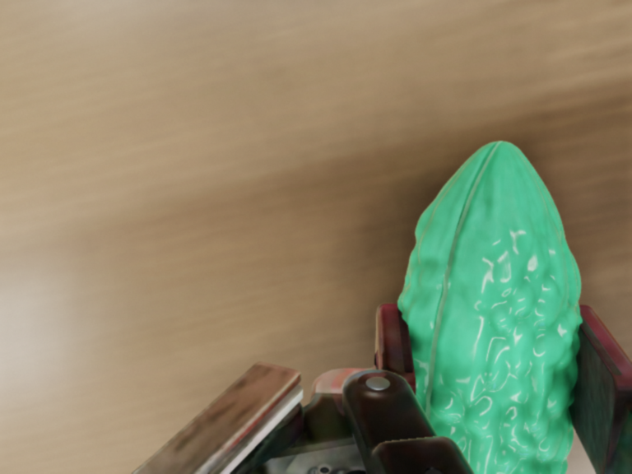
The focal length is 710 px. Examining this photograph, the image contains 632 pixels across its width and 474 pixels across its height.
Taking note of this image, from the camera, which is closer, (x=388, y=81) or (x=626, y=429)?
(x=626, y=429)

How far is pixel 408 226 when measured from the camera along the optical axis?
183 mm

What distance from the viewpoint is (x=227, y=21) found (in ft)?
0.559

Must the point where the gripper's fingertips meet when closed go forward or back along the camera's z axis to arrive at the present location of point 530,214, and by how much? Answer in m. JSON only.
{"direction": "back", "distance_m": 0.027}

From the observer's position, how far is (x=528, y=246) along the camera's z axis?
0.139m

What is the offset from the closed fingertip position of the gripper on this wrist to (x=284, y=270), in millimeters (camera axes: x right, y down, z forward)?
(-47, -15, 22)

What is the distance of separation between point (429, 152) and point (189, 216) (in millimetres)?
64

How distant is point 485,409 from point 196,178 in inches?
3.61

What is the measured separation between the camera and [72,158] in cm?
18.4

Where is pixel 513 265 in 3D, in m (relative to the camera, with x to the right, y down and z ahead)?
(0.038, 0.006, 0.138)

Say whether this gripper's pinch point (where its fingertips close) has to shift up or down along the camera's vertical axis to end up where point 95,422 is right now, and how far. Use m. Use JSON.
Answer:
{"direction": "down", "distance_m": 0.031}

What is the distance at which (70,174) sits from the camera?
18.5cm

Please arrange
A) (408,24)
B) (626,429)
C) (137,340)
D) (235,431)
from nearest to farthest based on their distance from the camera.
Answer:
(235,431), (626,429), (408,24), (137,340)

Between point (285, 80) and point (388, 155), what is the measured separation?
3.2cm

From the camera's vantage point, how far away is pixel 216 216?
0.610 ft

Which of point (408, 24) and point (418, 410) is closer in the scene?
point (418, 410)

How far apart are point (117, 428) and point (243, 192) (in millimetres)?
83

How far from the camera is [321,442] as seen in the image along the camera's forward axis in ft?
0.380

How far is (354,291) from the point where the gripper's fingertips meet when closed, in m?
0.037

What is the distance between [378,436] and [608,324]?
10.6 centimetres

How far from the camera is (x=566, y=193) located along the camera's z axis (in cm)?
17.7

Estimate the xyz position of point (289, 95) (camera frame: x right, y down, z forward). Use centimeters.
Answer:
(-0.7, -3.5, 17.5)

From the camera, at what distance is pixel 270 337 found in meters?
0.196

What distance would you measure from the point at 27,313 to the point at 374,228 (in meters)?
0.100

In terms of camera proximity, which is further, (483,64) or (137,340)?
(137,340)

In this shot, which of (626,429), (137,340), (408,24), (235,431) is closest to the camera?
(235,431)

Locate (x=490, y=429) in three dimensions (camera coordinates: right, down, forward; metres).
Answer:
(0.035, 0.039, 0.143)
